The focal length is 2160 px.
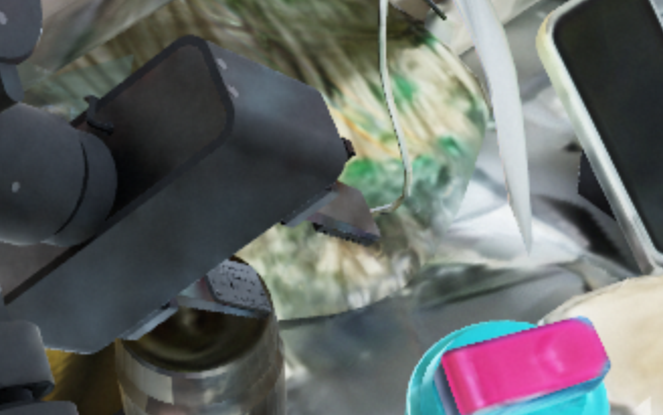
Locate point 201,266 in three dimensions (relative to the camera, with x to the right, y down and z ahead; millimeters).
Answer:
(-49, 22, 825)

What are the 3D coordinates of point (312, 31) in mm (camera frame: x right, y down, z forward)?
(-11, -102, 1257)

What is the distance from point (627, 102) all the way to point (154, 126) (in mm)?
456

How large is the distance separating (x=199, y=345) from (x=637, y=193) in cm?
27.5

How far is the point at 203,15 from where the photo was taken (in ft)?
4.046

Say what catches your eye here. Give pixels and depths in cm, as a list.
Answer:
- black phone [617, 25]: 116.2 cm

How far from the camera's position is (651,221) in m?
1.166

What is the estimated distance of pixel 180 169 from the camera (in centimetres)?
75.5

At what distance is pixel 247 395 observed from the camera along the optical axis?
1048 mm

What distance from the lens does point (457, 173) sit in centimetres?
122.5

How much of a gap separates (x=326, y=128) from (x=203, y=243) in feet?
0.207

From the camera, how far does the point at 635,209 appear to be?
1161 mm

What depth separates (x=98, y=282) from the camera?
2.633 ft

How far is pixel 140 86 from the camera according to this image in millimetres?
772

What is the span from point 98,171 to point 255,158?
55 millimetres
